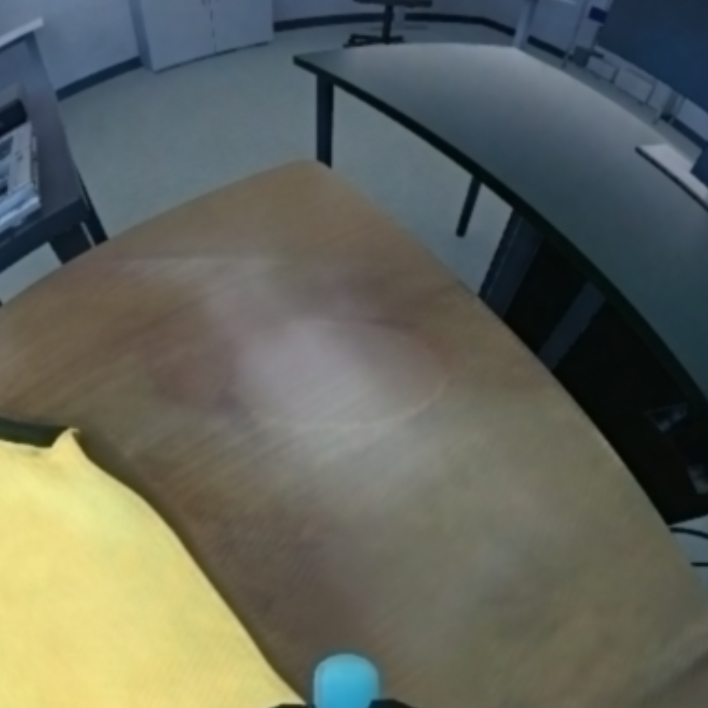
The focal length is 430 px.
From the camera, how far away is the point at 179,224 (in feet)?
0.727

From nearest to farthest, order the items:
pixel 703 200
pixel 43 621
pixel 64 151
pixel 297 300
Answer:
pixel 43 621 < pixel 297 300 < pixel 64 151 < pixel 703 200

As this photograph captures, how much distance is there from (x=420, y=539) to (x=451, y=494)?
0.020 metres

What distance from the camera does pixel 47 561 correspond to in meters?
0.117

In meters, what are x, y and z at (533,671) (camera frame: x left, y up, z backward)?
(-0.063, -0.105, -0.107)

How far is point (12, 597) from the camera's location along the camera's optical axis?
10.6cm

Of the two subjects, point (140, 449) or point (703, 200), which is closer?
point (140, 449)

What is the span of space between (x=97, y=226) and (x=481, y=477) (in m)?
0.783

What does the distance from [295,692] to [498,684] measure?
69 millimetres

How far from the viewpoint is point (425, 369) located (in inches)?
6.80

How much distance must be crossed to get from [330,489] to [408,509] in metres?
0.028

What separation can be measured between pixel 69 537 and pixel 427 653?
13.5cm

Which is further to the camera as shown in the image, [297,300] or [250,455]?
[297,300]

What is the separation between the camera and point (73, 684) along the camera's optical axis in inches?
3.63

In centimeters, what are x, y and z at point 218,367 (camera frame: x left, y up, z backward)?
(5.5, -0.5, -16.9)

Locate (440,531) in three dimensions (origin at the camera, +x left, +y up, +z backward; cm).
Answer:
(-3.0, -6.1, -13.5)

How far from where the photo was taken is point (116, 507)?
12.6cm

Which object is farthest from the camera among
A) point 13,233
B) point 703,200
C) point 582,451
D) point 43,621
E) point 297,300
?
point 703,200

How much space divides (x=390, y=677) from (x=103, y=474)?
0.396ft

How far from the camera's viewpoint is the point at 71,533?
123 millimetres

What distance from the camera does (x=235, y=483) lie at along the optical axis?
0.142 metres

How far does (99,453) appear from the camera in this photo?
14.5 centimetres

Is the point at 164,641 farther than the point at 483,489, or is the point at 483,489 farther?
the point at 483,489
